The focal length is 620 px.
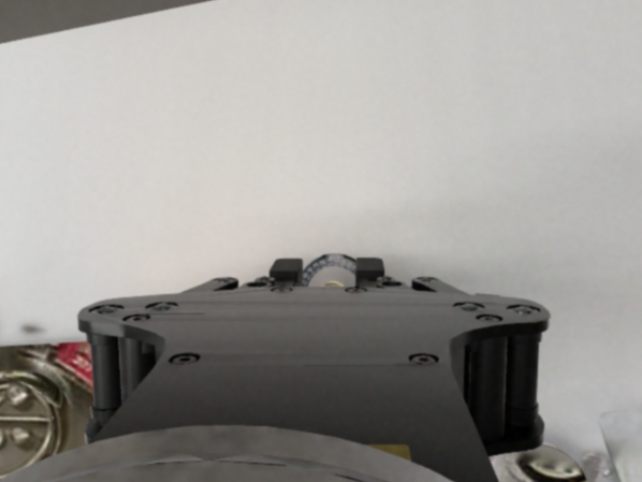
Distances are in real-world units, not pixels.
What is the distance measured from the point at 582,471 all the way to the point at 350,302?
107 millimetres

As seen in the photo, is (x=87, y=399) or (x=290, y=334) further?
(x=87, y=399)

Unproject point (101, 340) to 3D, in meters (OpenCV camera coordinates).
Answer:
(-0.041, 0.019, 0.120)

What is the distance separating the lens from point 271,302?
0.414 ft

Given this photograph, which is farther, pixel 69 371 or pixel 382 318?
pixel 69 371

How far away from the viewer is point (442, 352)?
9.6cm

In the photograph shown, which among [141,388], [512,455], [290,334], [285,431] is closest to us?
[285,431]

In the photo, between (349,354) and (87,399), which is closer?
(349,354)

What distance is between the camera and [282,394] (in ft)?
0.267

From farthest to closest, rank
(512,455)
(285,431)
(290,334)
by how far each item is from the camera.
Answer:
(512,455), (290,334), (285,431)

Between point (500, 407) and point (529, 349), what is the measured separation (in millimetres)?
12

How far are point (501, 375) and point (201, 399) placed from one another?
0.058 meters

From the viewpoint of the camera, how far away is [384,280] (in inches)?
6.29

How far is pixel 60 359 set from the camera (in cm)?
20.0

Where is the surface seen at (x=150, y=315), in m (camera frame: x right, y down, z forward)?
(-0.032, 0.014, 0.118)

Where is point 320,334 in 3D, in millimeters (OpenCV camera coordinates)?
(0, 16, 105)

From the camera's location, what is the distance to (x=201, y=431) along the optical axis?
3.7 centimetres

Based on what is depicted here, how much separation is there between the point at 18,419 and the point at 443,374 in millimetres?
156

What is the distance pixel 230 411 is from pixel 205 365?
0.055 ft

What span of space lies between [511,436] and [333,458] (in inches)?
3.58

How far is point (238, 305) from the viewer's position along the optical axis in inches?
4.89

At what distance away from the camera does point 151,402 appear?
0.080 metres

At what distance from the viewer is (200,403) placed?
0.260 ft
